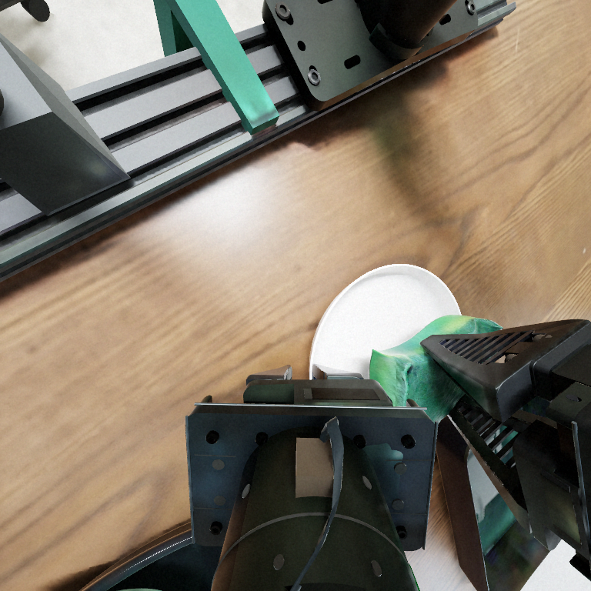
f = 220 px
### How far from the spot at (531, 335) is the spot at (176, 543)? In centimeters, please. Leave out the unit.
25.7

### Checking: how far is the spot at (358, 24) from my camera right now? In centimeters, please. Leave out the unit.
15.6

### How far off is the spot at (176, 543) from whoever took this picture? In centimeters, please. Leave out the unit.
14.7

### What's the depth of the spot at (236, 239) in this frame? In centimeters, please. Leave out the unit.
17.0

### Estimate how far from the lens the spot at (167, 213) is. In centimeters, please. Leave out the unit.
15.2

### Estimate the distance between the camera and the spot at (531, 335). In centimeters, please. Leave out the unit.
12.0

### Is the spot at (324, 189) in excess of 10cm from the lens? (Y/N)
Y

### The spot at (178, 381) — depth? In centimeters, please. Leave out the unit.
16.3

